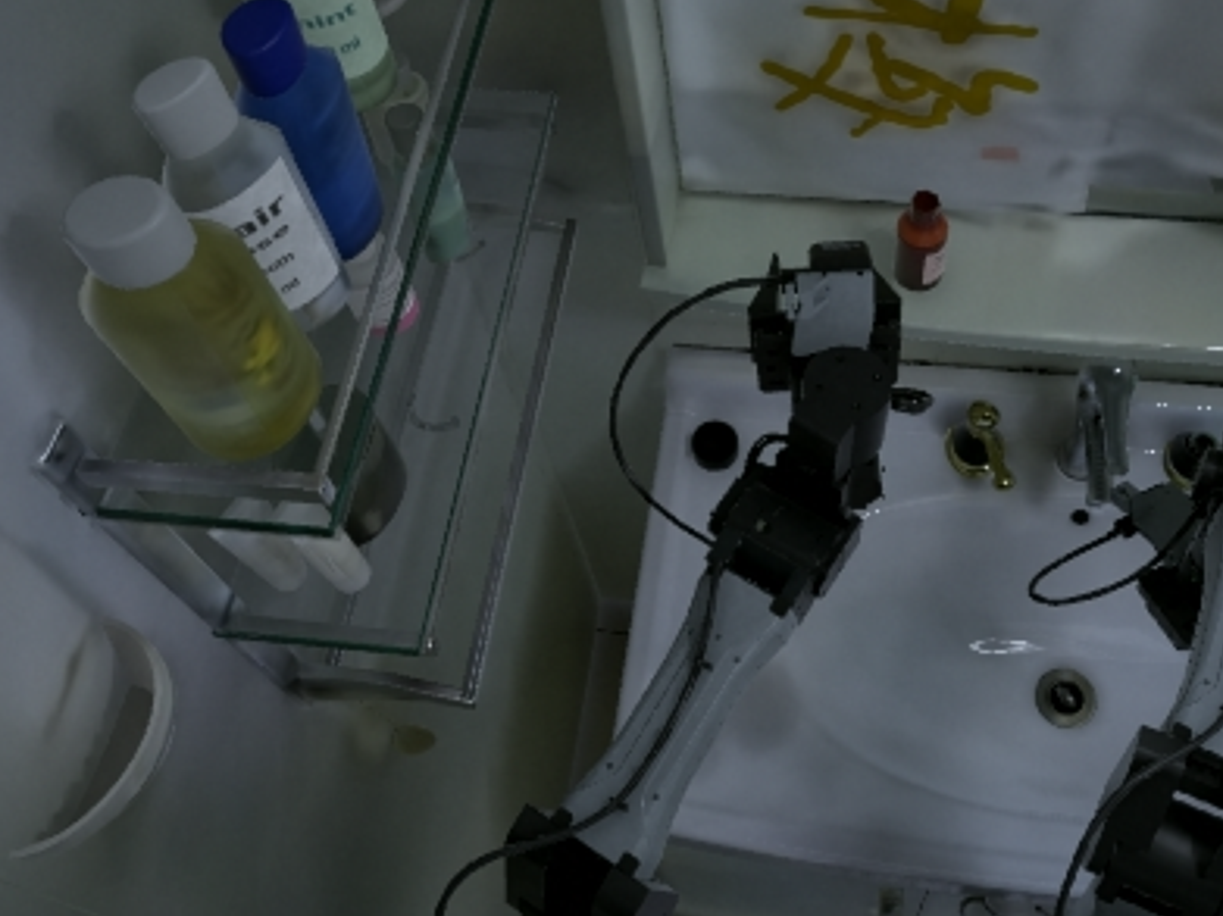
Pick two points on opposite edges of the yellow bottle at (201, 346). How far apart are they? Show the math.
Physical size: about 7.4 cm
Edges: (144, 385), (278, 295)
Size in the image = sqrt((278 - 144)^2 + (385 - 295)^2) = 161 px
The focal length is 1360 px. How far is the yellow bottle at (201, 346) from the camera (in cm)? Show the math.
Distance from the camera = focal length * physical size / size in the image = 1360 * 7.4 / 161 = 62.5 cm
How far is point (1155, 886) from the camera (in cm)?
83.7
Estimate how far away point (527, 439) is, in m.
1.09
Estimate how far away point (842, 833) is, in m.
1.23
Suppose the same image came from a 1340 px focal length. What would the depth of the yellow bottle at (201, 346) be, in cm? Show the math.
Distance from the camera = focal length * physical size / size in the image = 1340 * 7.4 / 161 = 61.6 cm
